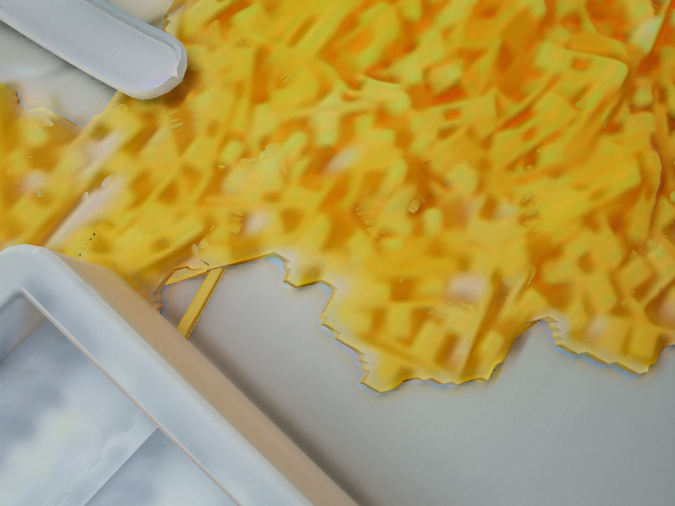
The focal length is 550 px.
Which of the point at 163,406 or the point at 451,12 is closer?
the point at 163,406

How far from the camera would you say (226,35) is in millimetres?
155

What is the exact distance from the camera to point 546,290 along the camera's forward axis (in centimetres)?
14.7

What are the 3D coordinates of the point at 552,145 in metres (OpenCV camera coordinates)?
(0.058, -0.029, 0.151)

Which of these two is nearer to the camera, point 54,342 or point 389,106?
point 54,342

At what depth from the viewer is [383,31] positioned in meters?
0.148

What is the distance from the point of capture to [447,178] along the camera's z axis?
0.148 m

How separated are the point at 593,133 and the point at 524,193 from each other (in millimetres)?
25

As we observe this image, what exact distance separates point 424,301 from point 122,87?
9.8 centimetres

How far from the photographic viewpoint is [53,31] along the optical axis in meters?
0.153

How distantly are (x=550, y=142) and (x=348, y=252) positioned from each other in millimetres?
63

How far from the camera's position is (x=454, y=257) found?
0.147 meters

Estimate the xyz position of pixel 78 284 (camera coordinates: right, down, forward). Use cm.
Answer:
(-4.9, 0.6, 10.6)

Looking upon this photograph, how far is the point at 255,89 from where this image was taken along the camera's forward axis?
0.501 ft

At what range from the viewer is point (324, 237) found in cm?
14.6

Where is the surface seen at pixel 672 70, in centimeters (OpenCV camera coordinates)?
(9.3, -5.1, 15.5)

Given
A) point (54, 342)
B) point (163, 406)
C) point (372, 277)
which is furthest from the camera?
point (372, 277)

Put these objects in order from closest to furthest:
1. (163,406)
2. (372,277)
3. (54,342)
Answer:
(163,406) < (54,342) < (372,277)

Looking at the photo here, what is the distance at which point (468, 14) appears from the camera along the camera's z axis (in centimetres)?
14.9

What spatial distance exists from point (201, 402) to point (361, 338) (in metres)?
0.051

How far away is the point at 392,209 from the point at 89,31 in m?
0.097
